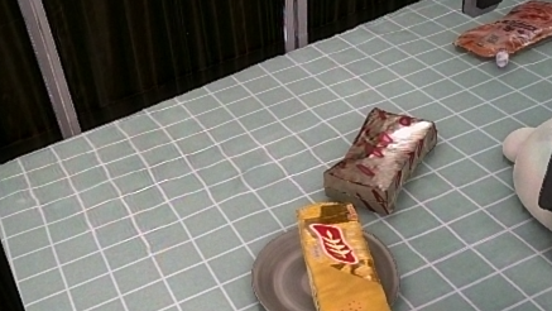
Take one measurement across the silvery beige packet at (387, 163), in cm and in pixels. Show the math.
True size ≈ 7.6 cm
Opposite edges: (353, 141), (409, 178)
Size in pixels = sqrt((409 - 353)^2 + (178 - 141)^2) = 67 px
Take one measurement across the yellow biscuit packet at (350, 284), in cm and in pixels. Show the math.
True size ≈ 6.1 cm
Opposite edges: (312, 293), (378, 278)
Size in pixels = sqrt((378 - 312)^2 + (293 - 278)^2) = 68 px
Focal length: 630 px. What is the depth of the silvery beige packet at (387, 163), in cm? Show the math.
Distance from the camera = focal length * true size / size in pixels = 630 * 7.6 / 67 = 71.5 cm
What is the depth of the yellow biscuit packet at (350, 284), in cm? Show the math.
Distance from the camera = focal length * true size / size in pixels = 630 * 6.1 / 68 = 56.5 cm
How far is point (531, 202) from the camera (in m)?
0.633
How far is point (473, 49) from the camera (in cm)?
89.2
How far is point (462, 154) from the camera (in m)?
0.735
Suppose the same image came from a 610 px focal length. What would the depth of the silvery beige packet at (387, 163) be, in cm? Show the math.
Distance from the camera = focal length * true size / size in pixels = 610 * 7.6 / 67 = 69.2 cm
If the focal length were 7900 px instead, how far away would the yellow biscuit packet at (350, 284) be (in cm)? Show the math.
Distance from the camera = focal length * true size / size in pixels = 7900 * 6.1 / 68 = 708.7 cm
